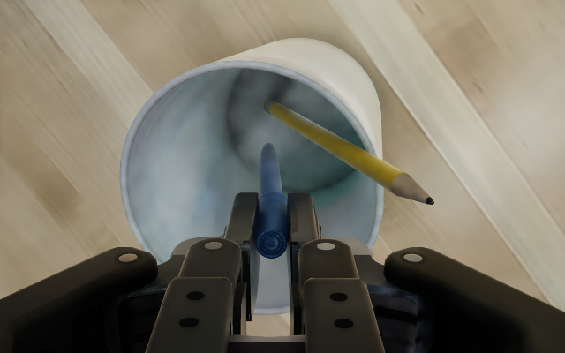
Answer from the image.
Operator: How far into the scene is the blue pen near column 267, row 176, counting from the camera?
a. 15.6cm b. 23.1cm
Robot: b. 23.1cm
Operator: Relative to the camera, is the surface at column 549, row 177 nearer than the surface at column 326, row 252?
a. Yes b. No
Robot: b. No
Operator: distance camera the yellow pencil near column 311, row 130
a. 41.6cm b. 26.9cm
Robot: b. 26.9cm
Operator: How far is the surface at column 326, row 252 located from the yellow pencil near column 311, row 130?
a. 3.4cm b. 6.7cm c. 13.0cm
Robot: c. 13.0cm
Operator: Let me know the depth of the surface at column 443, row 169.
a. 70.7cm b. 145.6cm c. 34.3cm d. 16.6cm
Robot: c. 34.3cm
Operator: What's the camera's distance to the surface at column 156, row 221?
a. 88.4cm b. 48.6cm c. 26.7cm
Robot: c. 26.7cm
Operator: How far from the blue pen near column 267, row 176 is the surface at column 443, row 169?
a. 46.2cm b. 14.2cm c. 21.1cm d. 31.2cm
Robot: b. 14.2cm
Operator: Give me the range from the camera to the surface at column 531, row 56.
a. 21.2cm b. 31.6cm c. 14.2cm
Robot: b. 31.6cm
